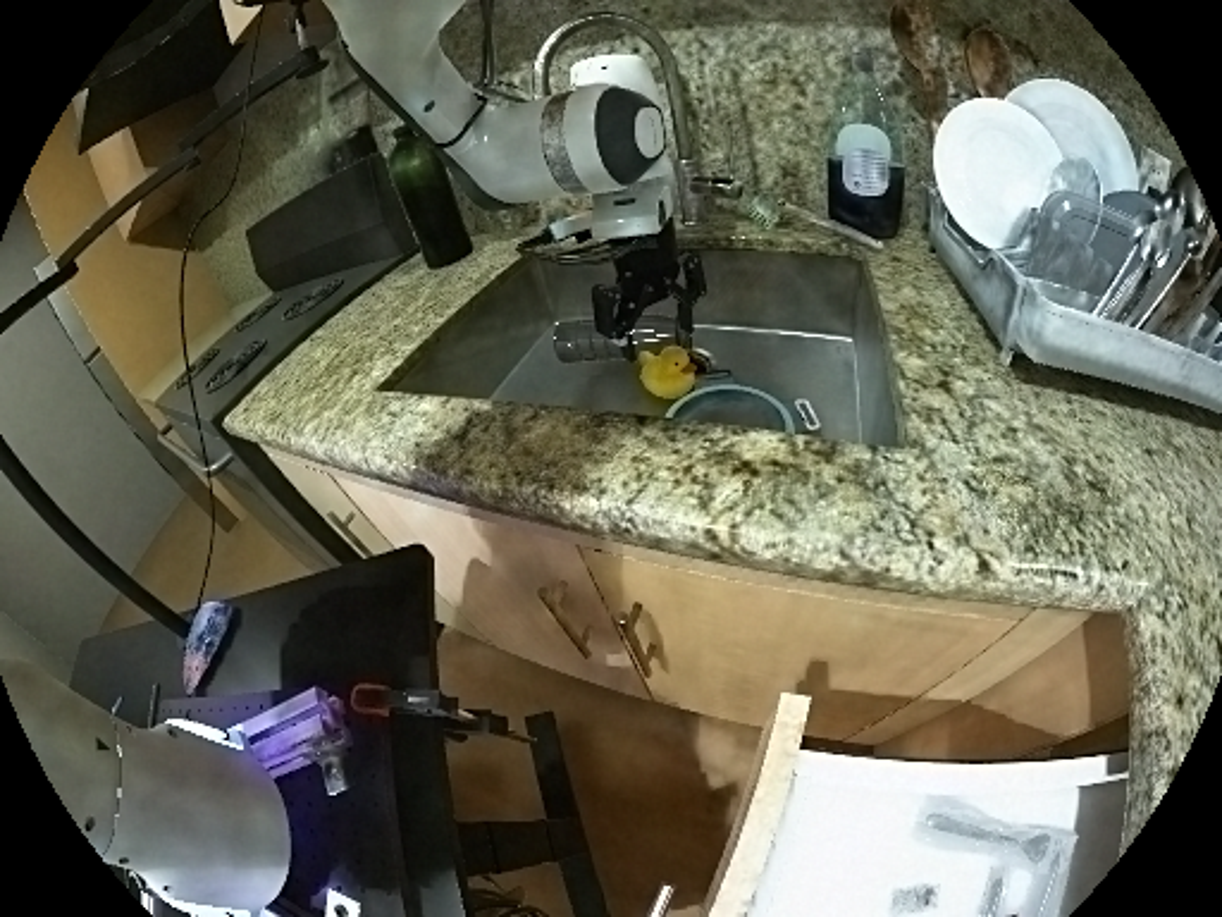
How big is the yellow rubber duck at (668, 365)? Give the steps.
Real size ≈ 6.7 cm
Edges: (668, 346), (668, 398)
Apparent size = 398 - 346 = 52 px
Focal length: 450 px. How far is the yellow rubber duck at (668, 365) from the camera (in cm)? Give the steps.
Depth = focal length · real size / apparent size = 450 · 6.7 / 52 = 58.0 cm
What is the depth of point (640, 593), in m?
0.425
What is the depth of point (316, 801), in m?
0.238
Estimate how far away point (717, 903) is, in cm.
13.9
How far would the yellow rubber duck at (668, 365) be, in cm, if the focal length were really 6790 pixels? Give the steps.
Depth = focal length · real size / apparent size = 6790 · 6.7 / 52 = 874.9 cm
